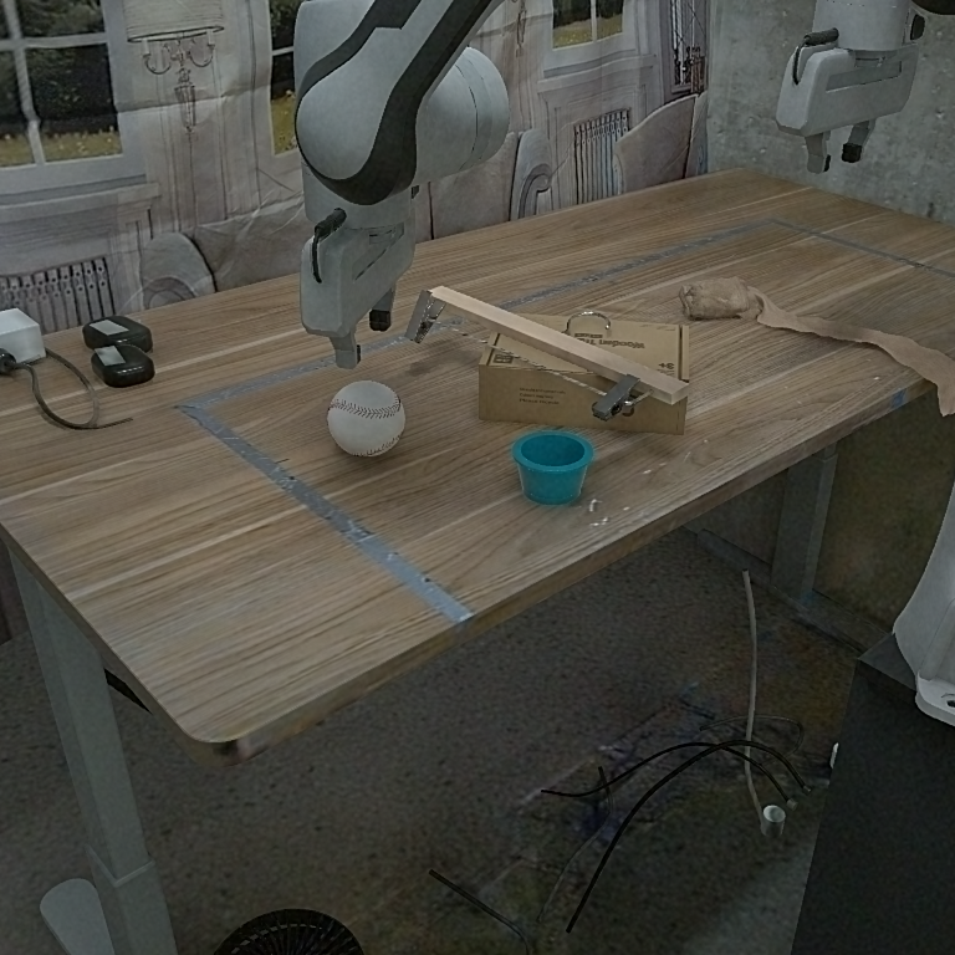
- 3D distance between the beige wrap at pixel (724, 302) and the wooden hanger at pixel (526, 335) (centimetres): 35
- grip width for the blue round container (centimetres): 6
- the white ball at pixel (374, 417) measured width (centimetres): 7
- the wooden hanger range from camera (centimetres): 112
